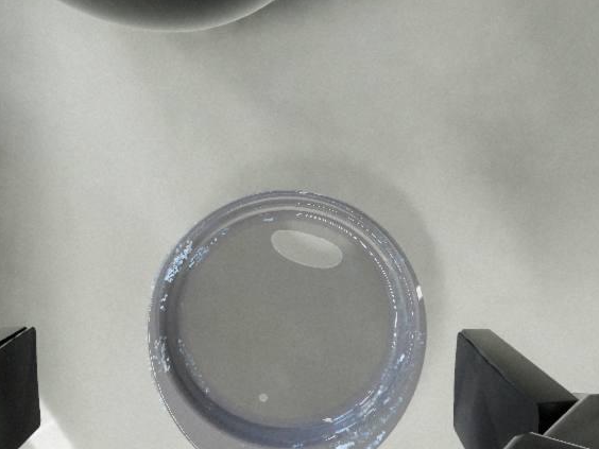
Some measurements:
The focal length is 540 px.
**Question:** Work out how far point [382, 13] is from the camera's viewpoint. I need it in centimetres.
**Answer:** Somewhere near 15.3 centimetres.

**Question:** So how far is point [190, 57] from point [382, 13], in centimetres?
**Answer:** Looks like 5.5 centimetres.

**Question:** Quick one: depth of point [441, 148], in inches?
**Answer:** It's about 6.2 inches away.

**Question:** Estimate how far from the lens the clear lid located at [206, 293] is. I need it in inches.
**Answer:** The camera is 6.0 inches from the clear lid located at [206, 293].

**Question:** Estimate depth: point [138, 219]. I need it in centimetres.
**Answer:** Estimated at 15.9 centimetres.

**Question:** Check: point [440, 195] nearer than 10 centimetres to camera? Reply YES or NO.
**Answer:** NO

